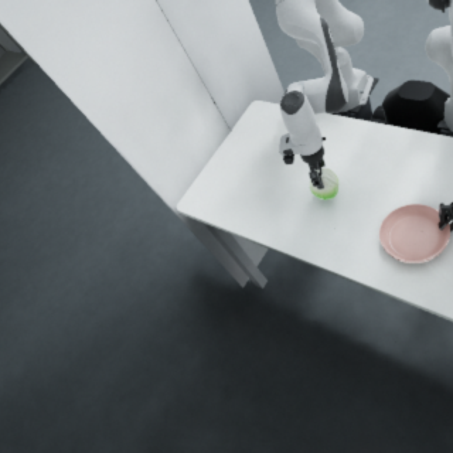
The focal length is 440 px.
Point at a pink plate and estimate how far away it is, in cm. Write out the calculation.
Position in the image: (405, 225)
Edges: (379, 233), (450, 233)
Span in the image = 450 - 379 = 71 px
Actual span: about 20.2 cm
Depth = focal length * actual span / span in the image = 440 * 20.2 / 71 = 125.2 cm
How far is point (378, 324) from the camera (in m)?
1.99
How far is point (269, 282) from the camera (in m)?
2.28
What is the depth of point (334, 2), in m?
1.48
